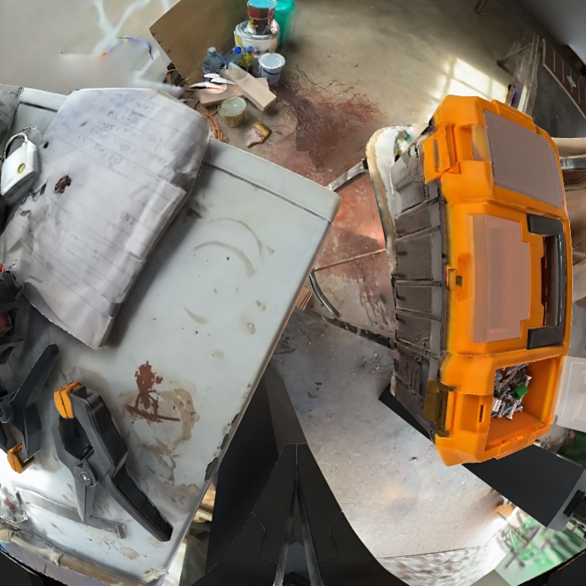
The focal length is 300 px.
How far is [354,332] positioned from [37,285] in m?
0.613

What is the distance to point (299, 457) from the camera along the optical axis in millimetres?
94

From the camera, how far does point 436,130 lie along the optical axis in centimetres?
26.3

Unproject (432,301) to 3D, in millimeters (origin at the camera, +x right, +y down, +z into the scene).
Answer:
(163, 9, 320)

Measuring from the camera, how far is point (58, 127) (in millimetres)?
184

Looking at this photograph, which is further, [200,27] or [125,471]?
[200,27]

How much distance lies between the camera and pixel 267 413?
1.947ft

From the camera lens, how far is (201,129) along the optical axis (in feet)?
0.639

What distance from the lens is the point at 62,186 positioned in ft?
0.607

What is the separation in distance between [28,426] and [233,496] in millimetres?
315

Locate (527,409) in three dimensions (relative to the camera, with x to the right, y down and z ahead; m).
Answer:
(0.323, 0.160, 0.294)

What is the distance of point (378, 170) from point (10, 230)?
47.4cm

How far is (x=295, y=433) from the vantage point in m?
0.621

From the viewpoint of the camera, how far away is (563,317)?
0.255 meters

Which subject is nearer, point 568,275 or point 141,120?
point 141,120

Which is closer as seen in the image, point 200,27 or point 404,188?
point 404,188

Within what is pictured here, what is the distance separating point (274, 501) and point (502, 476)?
0.748 metres
